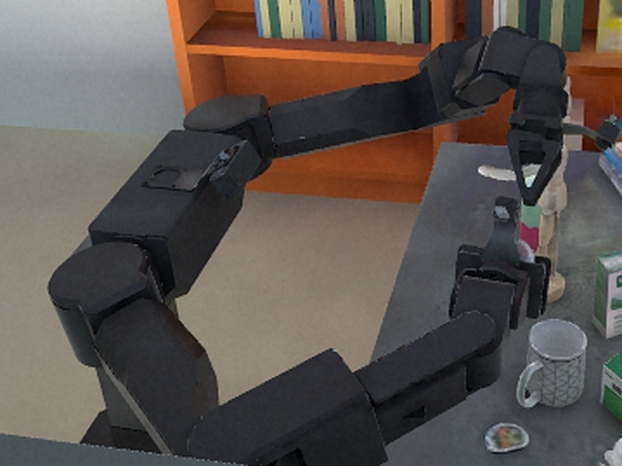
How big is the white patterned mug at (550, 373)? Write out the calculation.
Real span ~ 11.6 cm
Endpoints: (548, 404), (556, 319)
Apparent span = sqrt((556 - 548)**2 + (404 - 319)**2) = 85 px
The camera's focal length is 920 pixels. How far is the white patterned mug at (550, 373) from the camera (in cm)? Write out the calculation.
Distance = focal length * real span / apparent span = 920 * 11.6 / 85 = 125.6 cm
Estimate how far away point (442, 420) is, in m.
1.256
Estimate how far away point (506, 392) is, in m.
1.296
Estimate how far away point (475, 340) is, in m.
0.921
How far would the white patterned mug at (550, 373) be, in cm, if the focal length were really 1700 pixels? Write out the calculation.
Distance = focal length * real span / apparent span = 1700 * 11.6 / 85 = 232.0 cm
